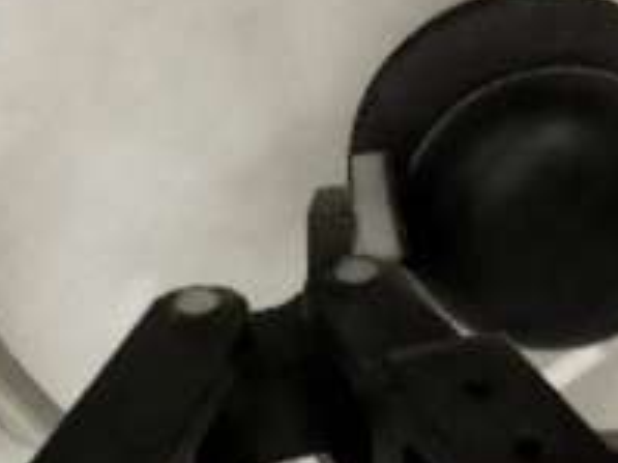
Point (582, 20) sits 158 mm from the camera.
Point (215, 312) sits 114 mm from the camera.
Point (178, 461) sits 96 mm from the camera.
Point (355, 175) sits 151 mm from the camera.
Point (572, 271) sits 149 mm from the camera.
